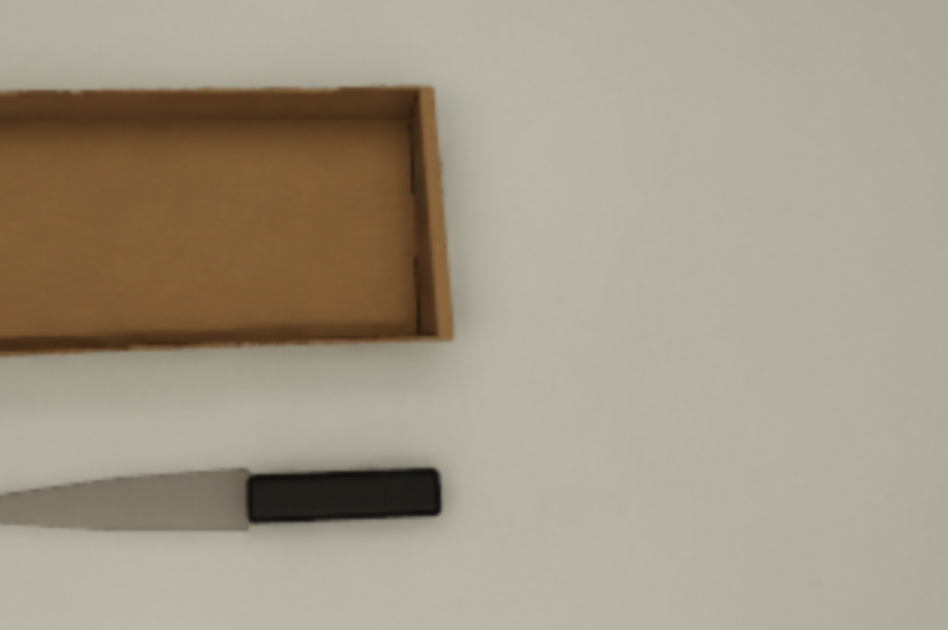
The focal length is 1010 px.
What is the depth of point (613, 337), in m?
0.502
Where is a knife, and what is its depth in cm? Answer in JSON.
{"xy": [166, 511], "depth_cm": 46.5}
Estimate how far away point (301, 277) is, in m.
0.496
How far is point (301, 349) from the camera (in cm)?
49.0
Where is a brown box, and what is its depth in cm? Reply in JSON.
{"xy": [364, 256], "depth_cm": 50.0}
